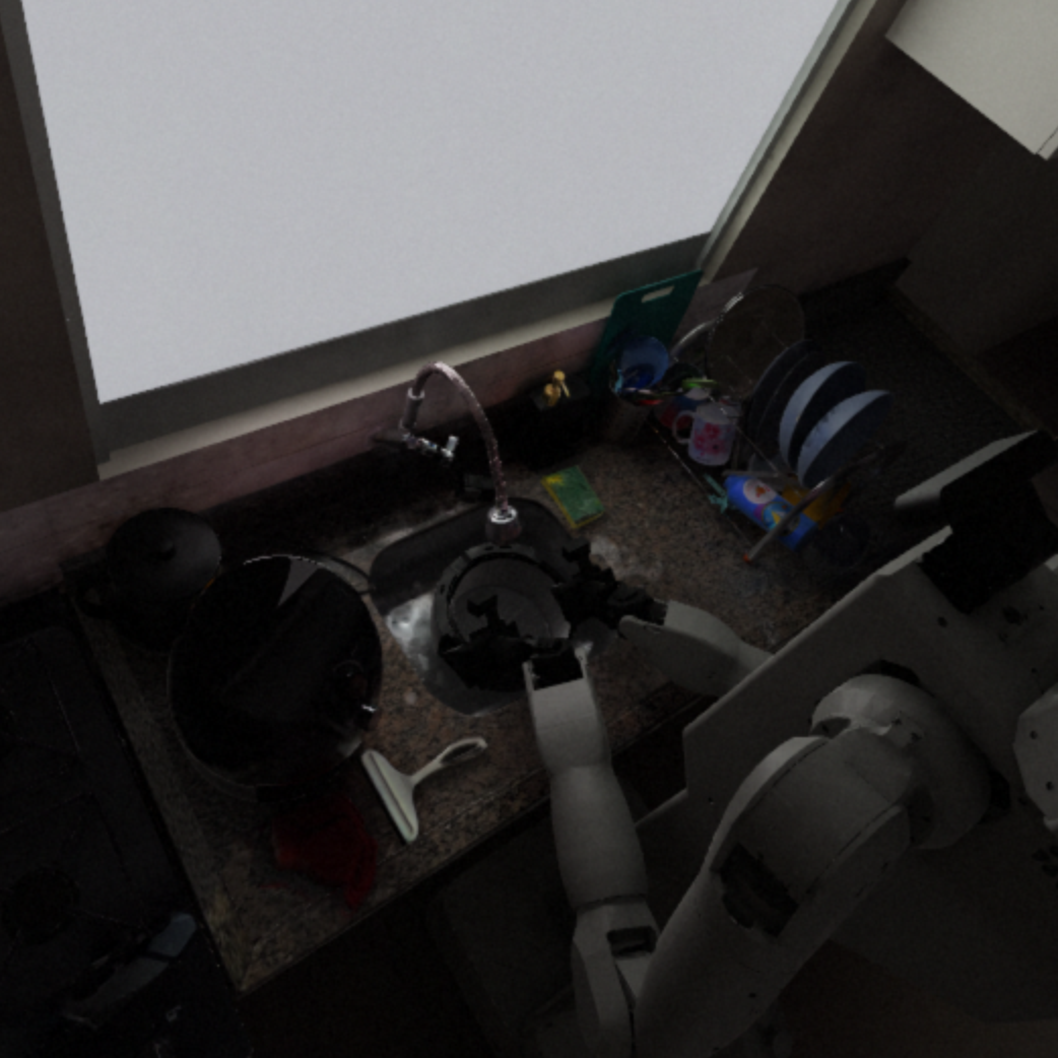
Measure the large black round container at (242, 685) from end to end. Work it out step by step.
True size ≈ 25.2 cm
Edge pixels: (166, 678), (383, 678)
Size in the image = 383 - 166 = 217 px
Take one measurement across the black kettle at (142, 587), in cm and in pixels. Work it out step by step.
True size ≈ 19.2 cm
Edge pixels: (115, 629), (192, 512)
Size in the image = sqrt((192 - 115)^2 + (629 - 512)^2) = 140 px
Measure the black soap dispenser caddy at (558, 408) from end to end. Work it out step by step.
True size ≈ 18.8 cm
Edge pixels: (532, 471), (573, 375)
Size in the image = sqrt((573 - 532)^2 + (471 - 375)^2) = 104 px
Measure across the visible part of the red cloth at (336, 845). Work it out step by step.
True size ≈ 14.8 cm
Edge pixels: (276, 814), (375, 866)
Size in the image = sqrt((375 - 276)^2 + (866 - 814)^2) = 112 px
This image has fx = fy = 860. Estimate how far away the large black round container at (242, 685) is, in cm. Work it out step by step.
Depth = focal length * true size / size in the image = 860 * 25.2 / 217 = 99.9 cm
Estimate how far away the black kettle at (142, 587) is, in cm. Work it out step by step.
Depth = focal length * true size / size in the image = 860 * 19.2 / 140 = 117.9 cm
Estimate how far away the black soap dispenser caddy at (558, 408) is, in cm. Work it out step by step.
Depth = focal length * true size / size in the image = 860 * 18.8 / 104 = 155.5 cm
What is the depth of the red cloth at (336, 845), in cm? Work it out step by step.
Depth = focal length * true size / size in the image = 860 * 14.8 / 112 = 113.6 cm
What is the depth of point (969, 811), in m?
0.72
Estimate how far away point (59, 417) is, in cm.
97.7
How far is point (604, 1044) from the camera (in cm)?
94.7
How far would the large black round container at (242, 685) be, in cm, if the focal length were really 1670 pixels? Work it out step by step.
Depth = focal length * true size / size in the image = 1670 * 25.2 / 217 = 193.9 cm
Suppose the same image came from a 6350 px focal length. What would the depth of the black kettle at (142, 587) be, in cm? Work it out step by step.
Depth = focal length * true size / size in the image = 6350 * 19.2 / 140 = 870.9 cm
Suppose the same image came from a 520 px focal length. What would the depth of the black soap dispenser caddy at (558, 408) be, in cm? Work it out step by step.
Depth = focal length * true size / size in the image = 520 * 18.8 / 104 = 94.0 cm
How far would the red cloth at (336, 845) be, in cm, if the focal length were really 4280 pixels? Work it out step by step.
Depth = focal length * true size / size in the image = 4280 * 14.8 / 112 = 565.6 cm
